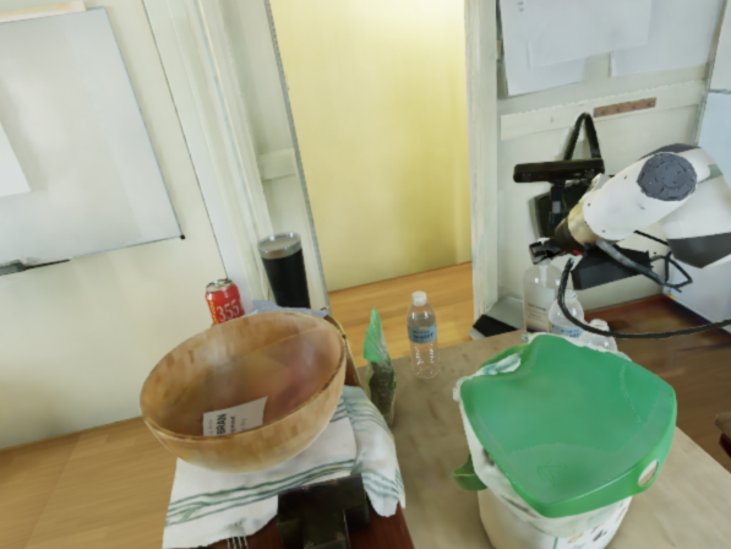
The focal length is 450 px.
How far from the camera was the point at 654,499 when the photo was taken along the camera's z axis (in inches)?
26.55

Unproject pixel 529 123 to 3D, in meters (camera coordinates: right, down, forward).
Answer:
(0.754, -0.697, 2.078)

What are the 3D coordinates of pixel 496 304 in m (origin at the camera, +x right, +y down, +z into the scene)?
(0.704, 0.161, 2.428)

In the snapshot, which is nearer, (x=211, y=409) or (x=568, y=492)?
(x=568, y=492)

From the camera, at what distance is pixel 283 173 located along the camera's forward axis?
1.945 meters

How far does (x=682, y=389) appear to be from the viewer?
202.8 cm

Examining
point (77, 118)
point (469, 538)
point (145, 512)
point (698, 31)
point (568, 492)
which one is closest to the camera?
point (568, 492)

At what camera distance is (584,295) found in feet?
8.481

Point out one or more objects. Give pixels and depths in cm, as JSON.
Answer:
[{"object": "green food pouch", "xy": [383, 370], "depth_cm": 79.4}, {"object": "water bottle", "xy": [430, 360], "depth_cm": 94.7}, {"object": "black tumbler", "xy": [282, 272], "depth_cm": 90.3}, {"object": "wooden bowl", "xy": [295, 374], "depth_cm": 72.9}]

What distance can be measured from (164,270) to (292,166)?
0.755 m

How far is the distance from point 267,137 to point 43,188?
3.008 ft

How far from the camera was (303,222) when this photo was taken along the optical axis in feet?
6.777

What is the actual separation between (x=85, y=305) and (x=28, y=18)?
3.760 feet

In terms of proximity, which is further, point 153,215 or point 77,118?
point 153,215

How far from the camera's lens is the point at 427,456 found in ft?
2.602

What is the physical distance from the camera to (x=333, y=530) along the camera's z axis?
1.550ft

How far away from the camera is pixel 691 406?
1937 mm

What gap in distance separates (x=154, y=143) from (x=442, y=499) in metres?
1.711
